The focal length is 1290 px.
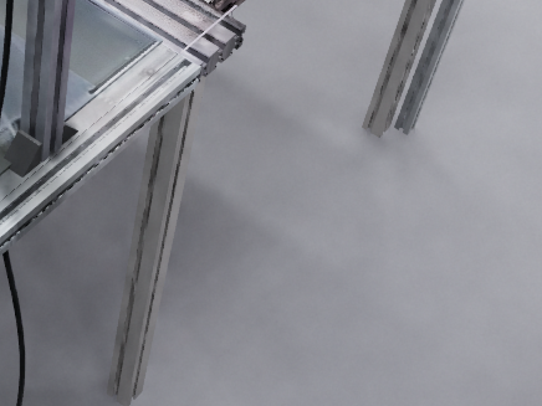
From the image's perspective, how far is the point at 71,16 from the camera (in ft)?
3.66

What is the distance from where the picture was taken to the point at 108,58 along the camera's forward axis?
1330 mm

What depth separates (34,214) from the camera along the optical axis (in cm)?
119.6

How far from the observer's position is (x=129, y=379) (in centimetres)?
188.5

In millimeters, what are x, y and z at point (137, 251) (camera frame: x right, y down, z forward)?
(-174, 63, 1683)

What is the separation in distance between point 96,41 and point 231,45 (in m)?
0.15

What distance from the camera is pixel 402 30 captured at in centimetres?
224.6

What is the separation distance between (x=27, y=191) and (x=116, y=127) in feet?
0.39

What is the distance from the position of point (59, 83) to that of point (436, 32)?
3.945 ft

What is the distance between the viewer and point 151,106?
130.3cm

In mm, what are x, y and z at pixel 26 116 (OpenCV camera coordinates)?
(-228, -81, 1197)

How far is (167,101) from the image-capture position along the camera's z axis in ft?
4.35

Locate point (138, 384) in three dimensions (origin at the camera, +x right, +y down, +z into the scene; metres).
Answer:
(-0.198, 0.271, 1.925)

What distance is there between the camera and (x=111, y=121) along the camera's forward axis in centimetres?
128.1

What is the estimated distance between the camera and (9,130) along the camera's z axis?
1.24 meters
